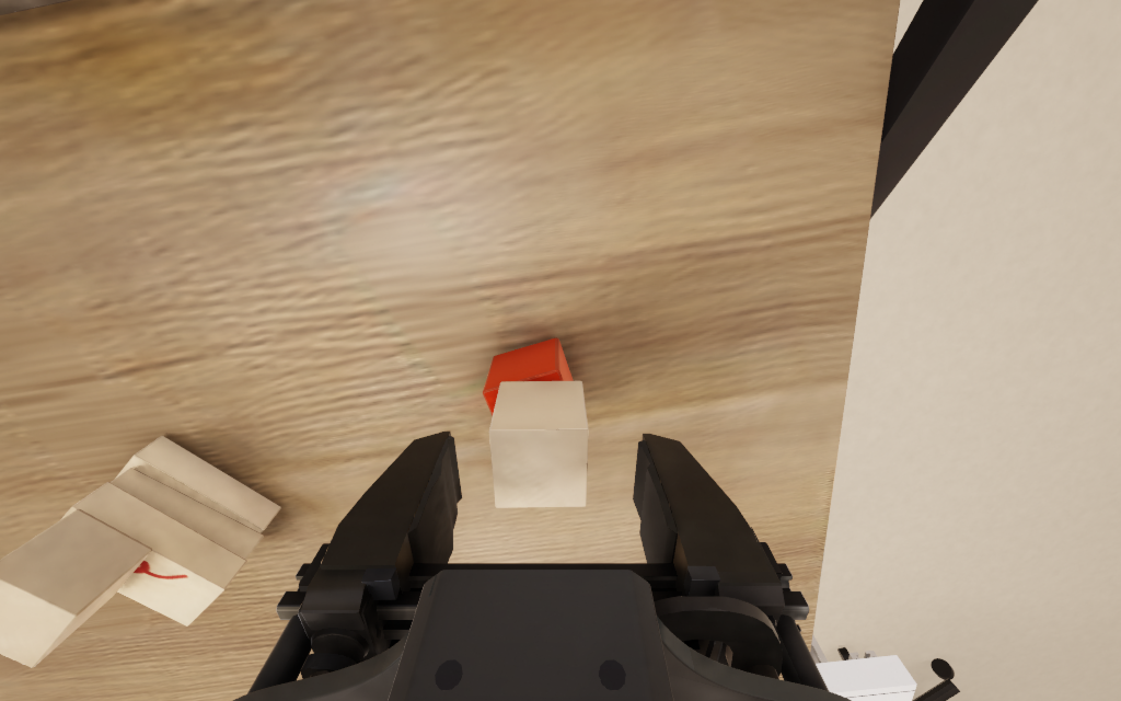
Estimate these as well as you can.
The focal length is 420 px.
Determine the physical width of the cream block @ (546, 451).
Around 29 mm across.
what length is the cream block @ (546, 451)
My estimate is 41 mm.
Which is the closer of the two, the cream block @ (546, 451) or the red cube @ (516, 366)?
The cream block is nearer the lens.
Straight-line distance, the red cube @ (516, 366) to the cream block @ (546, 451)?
Close to 46 mm.
